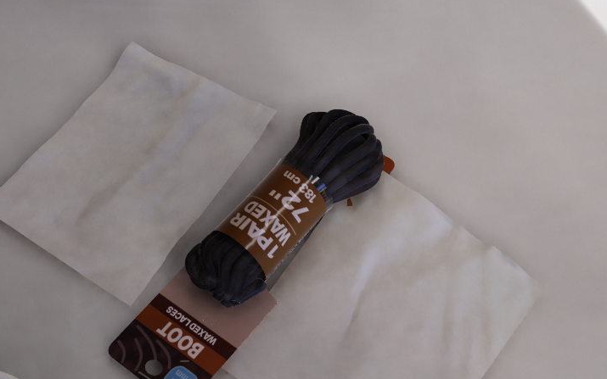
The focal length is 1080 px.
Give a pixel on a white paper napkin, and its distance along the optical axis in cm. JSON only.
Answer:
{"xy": [381, 353], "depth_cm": 44.5}

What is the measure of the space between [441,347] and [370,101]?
5.29 inches

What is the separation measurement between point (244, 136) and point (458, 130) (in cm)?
10.2

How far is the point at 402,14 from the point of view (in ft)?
1.79

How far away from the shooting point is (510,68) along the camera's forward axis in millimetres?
517

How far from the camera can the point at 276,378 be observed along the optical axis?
0.45 m

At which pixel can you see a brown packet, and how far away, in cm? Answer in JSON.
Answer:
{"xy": [176, 320], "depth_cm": 46.8}

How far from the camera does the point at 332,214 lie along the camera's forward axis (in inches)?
19.04

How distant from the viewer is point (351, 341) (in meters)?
0.45

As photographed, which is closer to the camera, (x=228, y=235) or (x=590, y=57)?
(x=228, y=235)

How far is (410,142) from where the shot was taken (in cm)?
50.3

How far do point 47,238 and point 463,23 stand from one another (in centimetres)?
22.7

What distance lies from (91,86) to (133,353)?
15.5cm

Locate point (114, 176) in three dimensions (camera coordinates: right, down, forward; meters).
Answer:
(-0.090, -0.006, 0.515)

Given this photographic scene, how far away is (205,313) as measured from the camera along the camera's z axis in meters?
0.47

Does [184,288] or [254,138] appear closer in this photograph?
[184,288]

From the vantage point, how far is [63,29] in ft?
1.88

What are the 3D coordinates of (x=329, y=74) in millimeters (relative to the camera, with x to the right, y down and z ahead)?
(13, -57, 532)

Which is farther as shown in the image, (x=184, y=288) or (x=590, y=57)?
(x=590, y=57)
